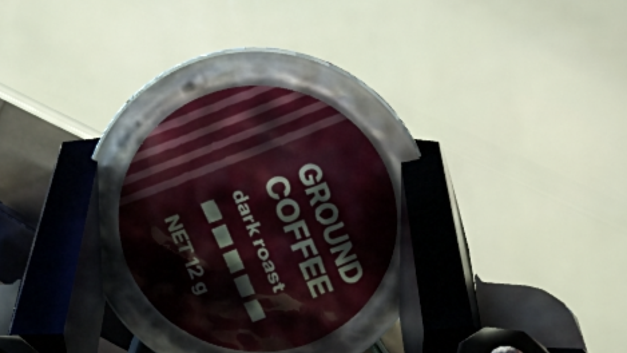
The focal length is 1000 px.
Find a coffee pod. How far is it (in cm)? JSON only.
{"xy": [274, 285], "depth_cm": 14.6}
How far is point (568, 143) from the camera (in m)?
0.361
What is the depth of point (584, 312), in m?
0.370
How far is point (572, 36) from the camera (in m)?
0.356
